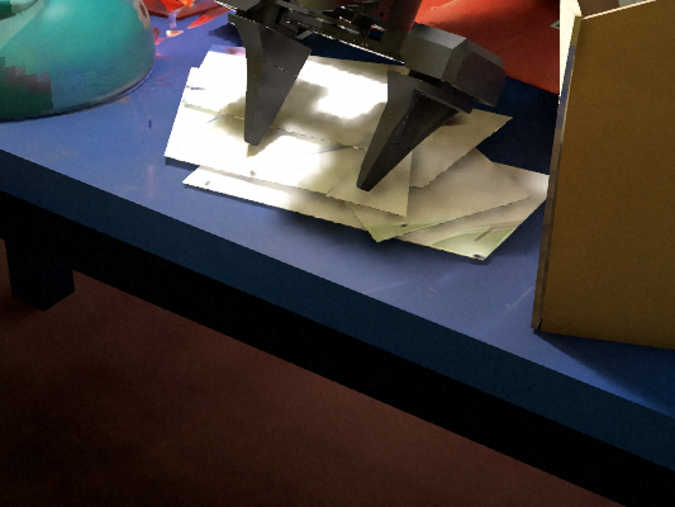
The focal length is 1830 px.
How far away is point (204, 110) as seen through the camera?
3.848 ft

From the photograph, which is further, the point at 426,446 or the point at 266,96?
the point at 426,446

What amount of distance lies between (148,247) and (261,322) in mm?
82

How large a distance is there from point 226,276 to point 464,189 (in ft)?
0.49

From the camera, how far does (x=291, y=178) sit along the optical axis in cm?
109.9

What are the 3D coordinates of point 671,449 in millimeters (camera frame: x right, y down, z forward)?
(167, 98, 917)

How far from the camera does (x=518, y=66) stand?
3.647 ft

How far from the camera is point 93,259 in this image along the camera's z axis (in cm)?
118.2

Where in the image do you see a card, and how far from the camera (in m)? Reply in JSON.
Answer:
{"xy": [495, 188], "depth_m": 1.089}

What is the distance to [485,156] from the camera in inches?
44.61

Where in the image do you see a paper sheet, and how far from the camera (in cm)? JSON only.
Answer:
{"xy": [465, 233], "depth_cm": 105.1}

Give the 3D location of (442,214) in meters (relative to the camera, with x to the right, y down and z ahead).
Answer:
(0.061, -0.022, 1.065)

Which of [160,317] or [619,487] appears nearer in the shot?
[619,487]

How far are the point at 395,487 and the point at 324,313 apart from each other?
592 mm

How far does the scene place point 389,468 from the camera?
161.9 centimetres

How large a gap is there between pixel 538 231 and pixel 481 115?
0.12 m

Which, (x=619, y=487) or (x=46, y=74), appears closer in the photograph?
(x=619, y=487)

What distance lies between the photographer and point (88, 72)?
118.6 cm

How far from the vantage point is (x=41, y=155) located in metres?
1.15
